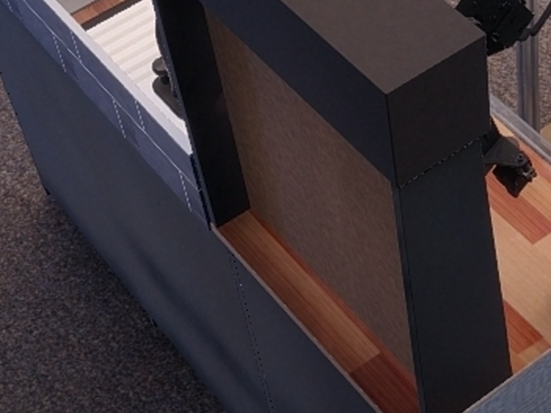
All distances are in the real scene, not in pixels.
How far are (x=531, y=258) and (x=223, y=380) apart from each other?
22.58 inches

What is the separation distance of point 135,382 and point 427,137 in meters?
1.089

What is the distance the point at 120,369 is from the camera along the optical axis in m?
2.013

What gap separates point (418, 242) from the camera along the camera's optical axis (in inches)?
41.16

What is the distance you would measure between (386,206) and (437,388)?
14.8 centimetres

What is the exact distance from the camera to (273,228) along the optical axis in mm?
1438

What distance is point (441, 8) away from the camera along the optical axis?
96.9 cm

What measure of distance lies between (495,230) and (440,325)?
0.295 m

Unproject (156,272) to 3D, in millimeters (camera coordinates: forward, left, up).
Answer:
(1852, 143, -79)

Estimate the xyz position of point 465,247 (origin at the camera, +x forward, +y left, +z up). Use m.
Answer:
(1.084, -0.134, -0.029)

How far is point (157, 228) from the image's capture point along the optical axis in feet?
5.632

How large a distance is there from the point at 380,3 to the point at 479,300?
0.269 m

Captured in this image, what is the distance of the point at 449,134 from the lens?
991 millimetres

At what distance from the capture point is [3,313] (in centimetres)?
210.1

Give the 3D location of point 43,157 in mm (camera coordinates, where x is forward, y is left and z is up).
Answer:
(2101, 317, 66)

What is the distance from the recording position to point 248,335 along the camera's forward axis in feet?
5.284

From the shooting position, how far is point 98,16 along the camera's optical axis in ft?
5.487
